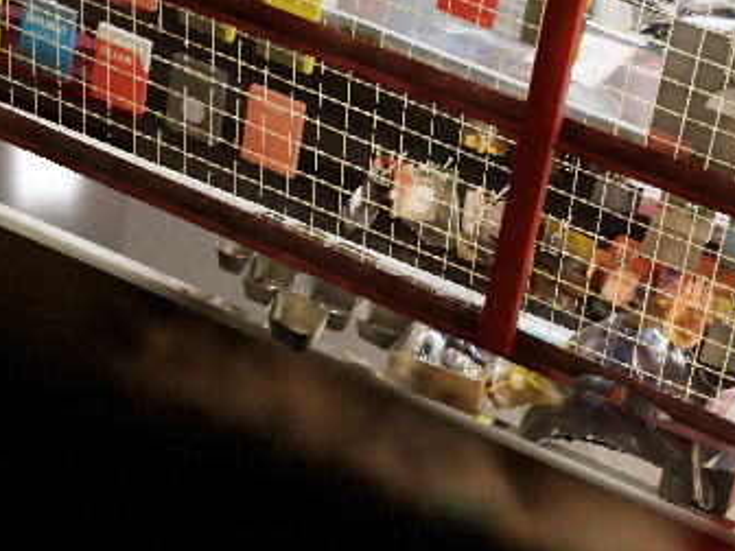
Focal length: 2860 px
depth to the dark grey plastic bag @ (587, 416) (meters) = 4.20
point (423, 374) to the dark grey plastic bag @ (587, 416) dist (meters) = 0.27
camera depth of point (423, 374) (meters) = 4.32
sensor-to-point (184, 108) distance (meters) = 4.36
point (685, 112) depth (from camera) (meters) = 3.94
